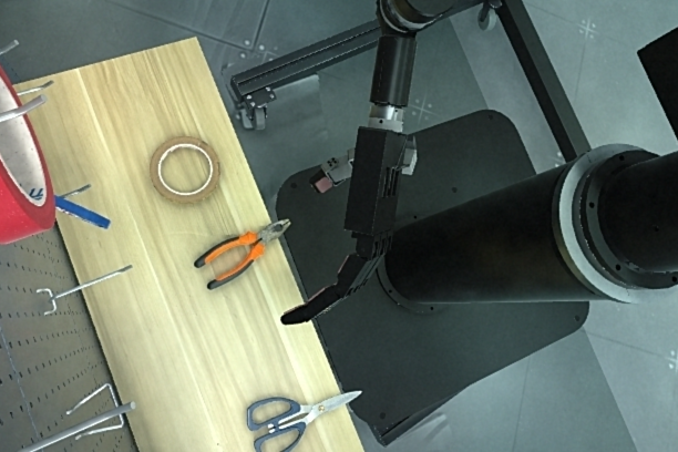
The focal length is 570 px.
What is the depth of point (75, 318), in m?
0.747
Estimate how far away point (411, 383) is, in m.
1.130
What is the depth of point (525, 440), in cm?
159.0
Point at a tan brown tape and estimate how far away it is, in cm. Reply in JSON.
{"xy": [155, 177], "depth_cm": 87.6}
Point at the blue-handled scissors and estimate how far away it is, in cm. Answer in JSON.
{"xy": [274, 432], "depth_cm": 84.2}
